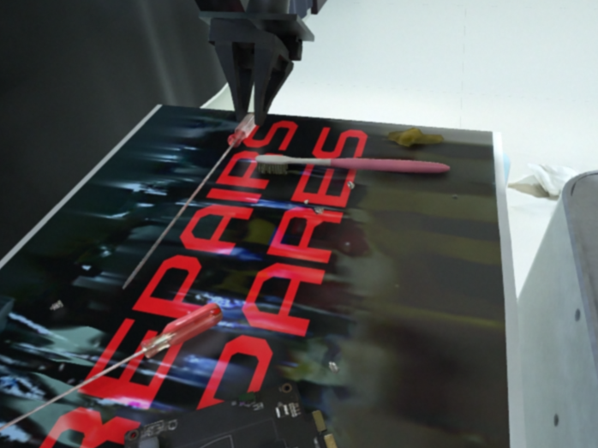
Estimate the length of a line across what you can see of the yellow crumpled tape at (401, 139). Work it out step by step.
Physical size: about 5.6 cm
Edges: (387, 138), (441, 134)
Apparent size = sqrt((441 - 387)^2 + (138 - 134)^2) = 54 px
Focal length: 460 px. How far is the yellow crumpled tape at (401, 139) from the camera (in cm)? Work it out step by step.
Distance = focal length * physical size / apparent size = 460 * 5.6 / 54 = 47.7 cm
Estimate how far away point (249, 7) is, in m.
0.439
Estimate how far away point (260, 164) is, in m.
0.439
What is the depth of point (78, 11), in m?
0.529
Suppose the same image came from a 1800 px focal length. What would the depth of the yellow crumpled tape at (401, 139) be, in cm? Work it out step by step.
Distance = focal length * physical size / apparent size = 1800 * 5.6 / 54 = 186.7 cm
